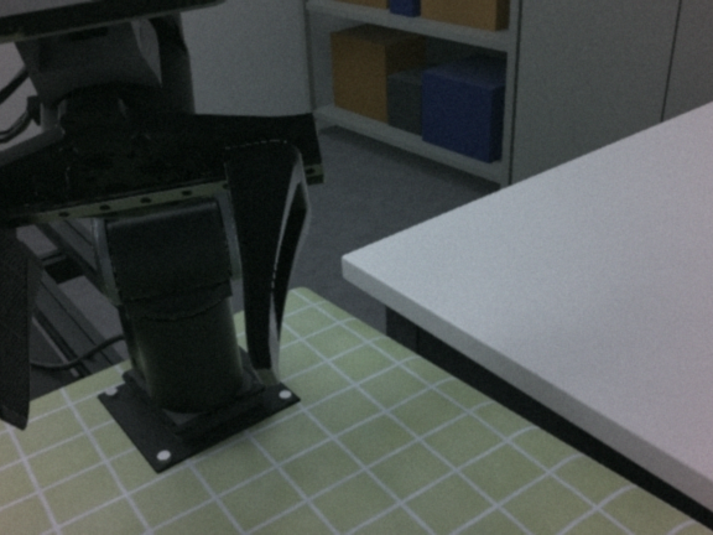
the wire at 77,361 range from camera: 68.3cm
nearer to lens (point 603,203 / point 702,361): Point 702,361
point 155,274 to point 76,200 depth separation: 23.9cm
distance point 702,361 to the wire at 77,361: 52.1cm
